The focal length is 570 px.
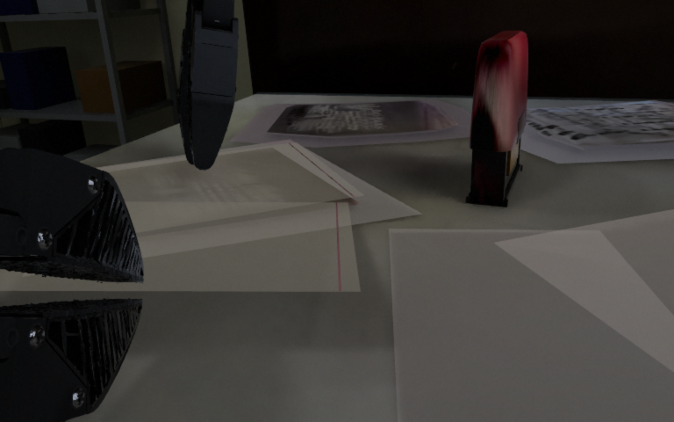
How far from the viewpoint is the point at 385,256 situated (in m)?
0.278

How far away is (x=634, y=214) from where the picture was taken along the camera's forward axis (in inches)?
12.37

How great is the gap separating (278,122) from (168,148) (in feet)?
0.361

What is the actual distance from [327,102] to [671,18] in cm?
38.2

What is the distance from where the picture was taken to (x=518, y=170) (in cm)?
37.8

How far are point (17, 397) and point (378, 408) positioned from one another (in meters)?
0.102

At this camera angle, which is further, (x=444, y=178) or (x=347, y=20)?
(x=347, y=20)

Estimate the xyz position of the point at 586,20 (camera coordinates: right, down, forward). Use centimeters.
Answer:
(28.1, -21.4, 64.0)

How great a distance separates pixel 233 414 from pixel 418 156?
0.967 ft

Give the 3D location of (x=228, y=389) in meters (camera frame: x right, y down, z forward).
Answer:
(-0.036, 0.059, 0.189)

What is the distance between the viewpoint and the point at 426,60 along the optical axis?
0.717 metres

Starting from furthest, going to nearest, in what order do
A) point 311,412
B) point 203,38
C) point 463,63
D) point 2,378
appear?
point 463,63 → point 203,38 → point 311,412 → point 2,378

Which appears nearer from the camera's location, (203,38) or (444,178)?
(203,38)

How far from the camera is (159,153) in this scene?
1.568 ft

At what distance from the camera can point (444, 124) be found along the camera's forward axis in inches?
20.14

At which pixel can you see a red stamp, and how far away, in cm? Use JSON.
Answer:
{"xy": [491, 143], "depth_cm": 31.9}

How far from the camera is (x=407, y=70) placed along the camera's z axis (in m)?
0.730

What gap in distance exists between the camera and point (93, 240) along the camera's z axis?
14.8 cm
